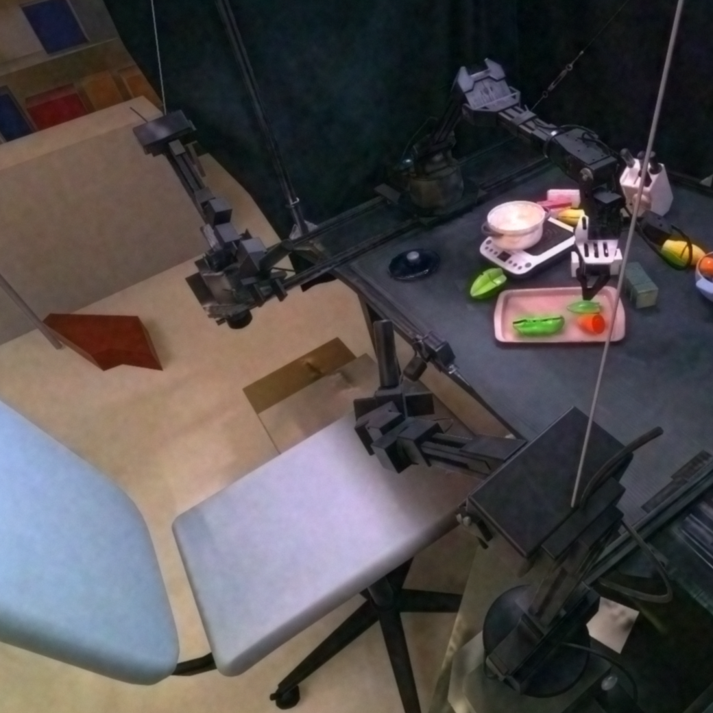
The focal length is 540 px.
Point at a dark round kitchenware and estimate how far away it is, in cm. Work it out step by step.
Position in the image: (421, 264)
Edges: (388, 264), (440, 264)
Apparent size = 440 - 388 = 52 px
Actual size ≈ 11.8 cm
Depth = focal length · actual size / apparent size = 540 · 11.8 / 52 = 122.5 cm
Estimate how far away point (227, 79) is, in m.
1.12
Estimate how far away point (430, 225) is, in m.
1.32
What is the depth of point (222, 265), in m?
1.12
